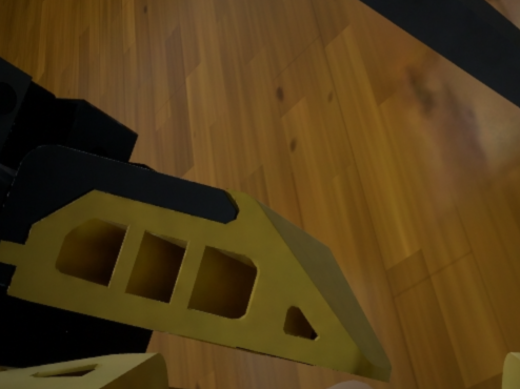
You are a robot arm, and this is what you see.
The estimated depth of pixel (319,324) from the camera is 101 millimetres.
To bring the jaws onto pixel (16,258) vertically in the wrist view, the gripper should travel 3 millimetres up.
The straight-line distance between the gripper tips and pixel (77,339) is 93 millimetres.
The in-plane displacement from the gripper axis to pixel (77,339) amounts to 61 millimetres left and 31 millimetres down.
